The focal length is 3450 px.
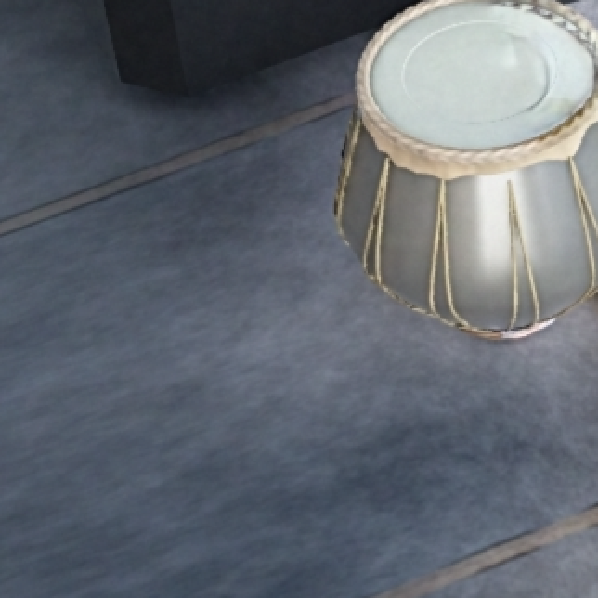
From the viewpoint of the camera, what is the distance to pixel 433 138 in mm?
3477

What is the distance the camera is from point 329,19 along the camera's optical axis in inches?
156.76

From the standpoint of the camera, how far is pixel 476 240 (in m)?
3.506

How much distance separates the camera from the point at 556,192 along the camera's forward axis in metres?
3.495

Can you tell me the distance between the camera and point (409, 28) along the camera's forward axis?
359.9 centimetres

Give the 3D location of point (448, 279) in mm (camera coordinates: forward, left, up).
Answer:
(3532, -152, 20)

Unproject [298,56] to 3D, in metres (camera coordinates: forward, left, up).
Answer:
(4.002, 0.001, 0.281)

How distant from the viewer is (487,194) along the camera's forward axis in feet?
11.419

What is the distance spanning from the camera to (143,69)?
3.974m

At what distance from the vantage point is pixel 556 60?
3.541 m
